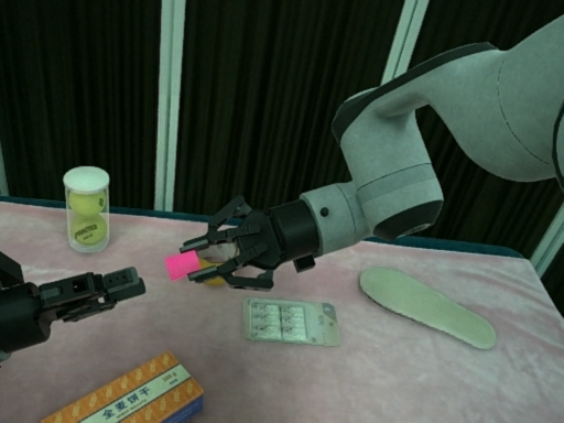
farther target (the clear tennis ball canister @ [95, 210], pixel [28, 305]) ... The clear tennis ball canister @ [95, 210]
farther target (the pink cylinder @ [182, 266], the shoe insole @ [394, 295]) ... The shoe insole
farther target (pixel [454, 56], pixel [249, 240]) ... Pixel [249, 240]
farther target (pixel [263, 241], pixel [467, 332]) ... Pixel [467, 332]
